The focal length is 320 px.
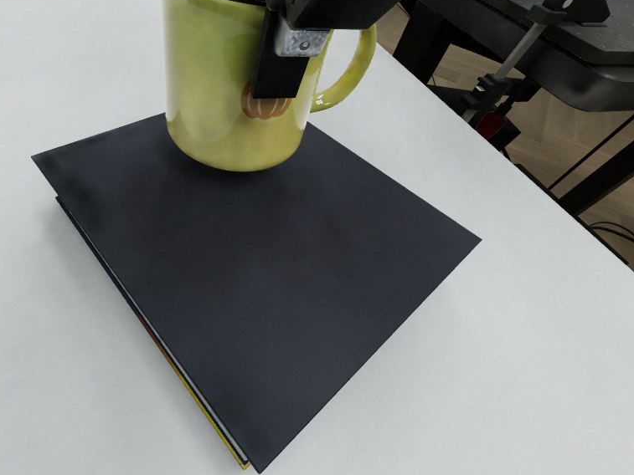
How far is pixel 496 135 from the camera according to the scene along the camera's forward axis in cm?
114.1

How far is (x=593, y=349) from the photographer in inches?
11.27

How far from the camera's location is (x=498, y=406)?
230mm

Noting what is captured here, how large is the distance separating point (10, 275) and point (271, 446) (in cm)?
19.6

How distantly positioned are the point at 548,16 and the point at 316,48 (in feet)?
1.362

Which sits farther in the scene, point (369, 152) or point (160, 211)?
point (369, 152)

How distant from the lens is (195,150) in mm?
174

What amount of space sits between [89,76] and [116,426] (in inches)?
14.78

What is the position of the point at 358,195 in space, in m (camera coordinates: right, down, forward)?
(0.020, -0.028, 0.250)

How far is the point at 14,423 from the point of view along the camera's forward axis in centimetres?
12.3

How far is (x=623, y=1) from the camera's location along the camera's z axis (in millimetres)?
606

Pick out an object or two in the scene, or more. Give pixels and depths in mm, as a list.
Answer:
- dark blue book (273, 300): 172 mm

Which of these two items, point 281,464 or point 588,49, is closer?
point 281,464

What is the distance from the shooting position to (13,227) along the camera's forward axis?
0.185m

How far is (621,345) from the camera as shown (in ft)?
0.977

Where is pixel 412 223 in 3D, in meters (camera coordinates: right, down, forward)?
(0.055, -0.007, 0.247)

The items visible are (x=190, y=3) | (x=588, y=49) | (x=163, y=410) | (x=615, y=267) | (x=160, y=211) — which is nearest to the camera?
(x=190, y=3)

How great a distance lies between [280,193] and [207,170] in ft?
0.180
